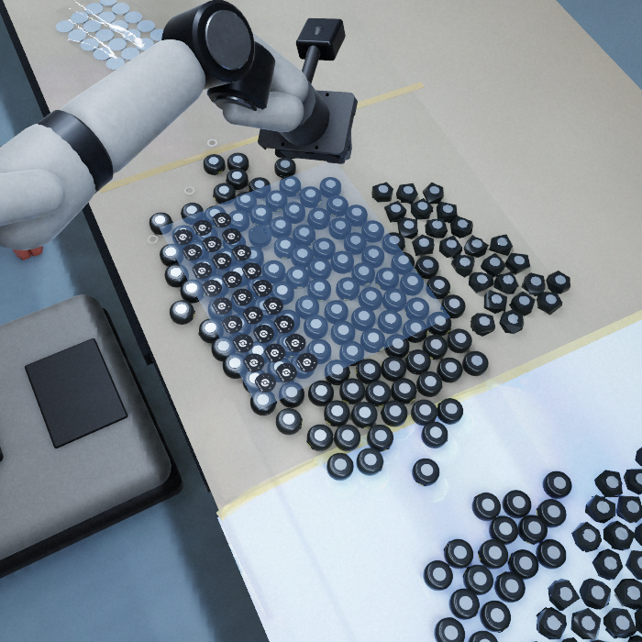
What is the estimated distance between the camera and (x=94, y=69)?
3.398 ft

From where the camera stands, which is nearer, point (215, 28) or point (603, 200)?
point (215, 28)

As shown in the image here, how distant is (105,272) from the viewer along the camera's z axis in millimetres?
1742

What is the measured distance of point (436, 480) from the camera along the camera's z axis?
718mm

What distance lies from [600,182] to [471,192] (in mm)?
183

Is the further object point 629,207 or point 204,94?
point 204,94

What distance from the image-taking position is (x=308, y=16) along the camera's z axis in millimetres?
1112

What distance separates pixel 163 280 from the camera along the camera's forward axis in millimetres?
849

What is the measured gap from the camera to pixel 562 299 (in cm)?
85.5

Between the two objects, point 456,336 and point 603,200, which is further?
point 603,200

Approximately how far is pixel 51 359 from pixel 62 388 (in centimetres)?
7.2

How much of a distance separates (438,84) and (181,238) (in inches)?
18.47

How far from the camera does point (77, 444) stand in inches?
50.94

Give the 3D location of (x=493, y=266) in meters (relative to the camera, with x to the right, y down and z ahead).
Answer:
(0.218, -0.068, 0.862)

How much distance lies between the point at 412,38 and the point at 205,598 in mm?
1106

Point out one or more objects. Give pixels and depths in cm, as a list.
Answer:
- transparent blue sheet (350,306): 82.0 cm

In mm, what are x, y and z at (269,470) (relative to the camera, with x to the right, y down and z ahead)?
(-57, 164, 728)

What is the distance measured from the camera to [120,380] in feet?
4.499
